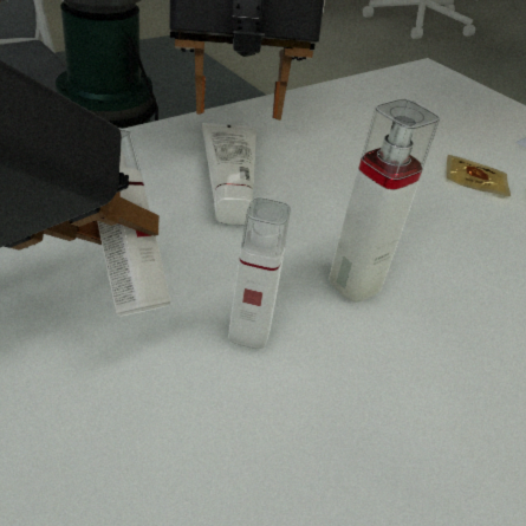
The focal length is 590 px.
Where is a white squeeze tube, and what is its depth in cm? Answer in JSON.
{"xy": [228, 157], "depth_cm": 59.7}
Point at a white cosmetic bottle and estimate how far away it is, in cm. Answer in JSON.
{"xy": [131, 272], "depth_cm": 37.3}
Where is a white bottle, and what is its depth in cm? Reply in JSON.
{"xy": [253, 278], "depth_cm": 40.2}
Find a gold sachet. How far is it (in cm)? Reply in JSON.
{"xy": [462, 169], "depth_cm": 67.5}
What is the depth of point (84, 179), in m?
0.28
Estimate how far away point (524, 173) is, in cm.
69.3
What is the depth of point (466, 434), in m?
0.41
